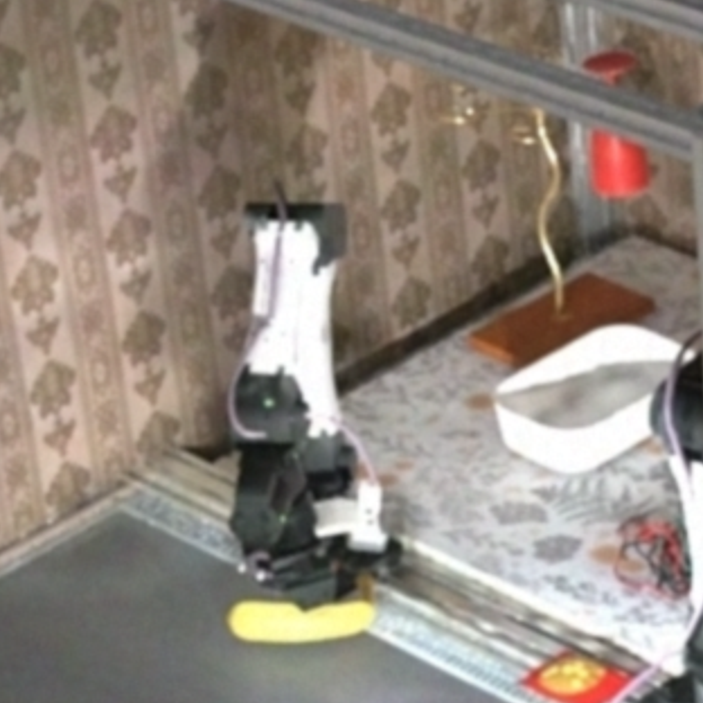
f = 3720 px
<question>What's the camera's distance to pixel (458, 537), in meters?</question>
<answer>4.25 meters</answer>
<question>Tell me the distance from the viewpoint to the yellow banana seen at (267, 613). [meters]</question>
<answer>4.07 meters</answer>
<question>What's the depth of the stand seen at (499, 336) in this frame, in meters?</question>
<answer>4.61 meters</answer>
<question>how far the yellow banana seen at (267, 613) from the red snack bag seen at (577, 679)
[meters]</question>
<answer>0.37 meters</answer>
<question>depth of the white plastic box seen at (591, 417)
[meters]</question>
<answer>4.44 meters</answer>
